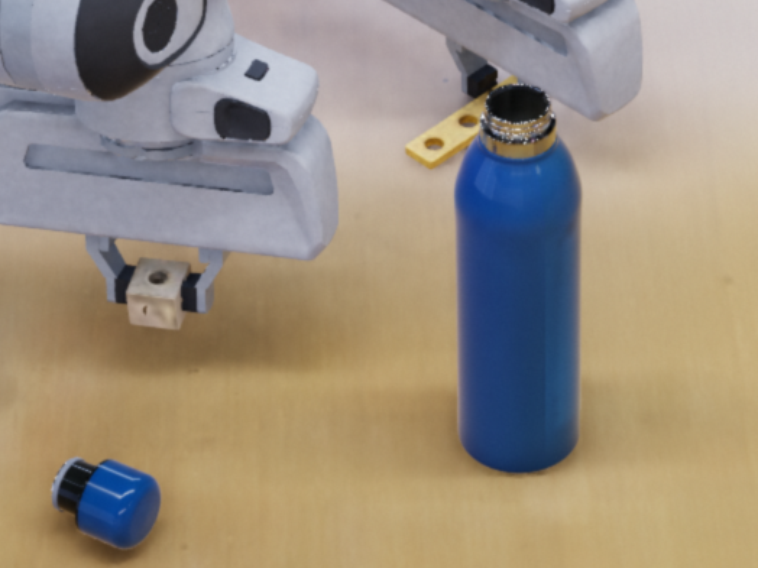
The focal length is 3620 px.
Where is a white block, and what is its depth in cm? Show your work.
Pixel: (156, 281)
Endpoints: (153, 326), (160, 258)
Size in pixels = sqrt((160 - 153)**2 + (326 - 258)**2) = 68 px
Physical size ~ 3.9 cm
Depth = focal length * physical size / size in pixels = 3620 * 3.9 / 68 = 207.6 cm
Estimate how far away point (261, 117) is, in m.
1.95
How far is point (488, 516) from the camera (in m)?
1.98
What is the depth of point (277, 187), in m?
1.98
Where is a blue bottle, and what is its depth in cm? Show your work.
Pixel: (530, 292)
Endpoints: (456, 278), (581, 278)
Size in pixels = 581 - 456 = 125 px
Physical size ~ 6.7 cm
Depth = focal length * physical size / size in pixels = 3620 * 6.7 / 125 = 194.0 cm
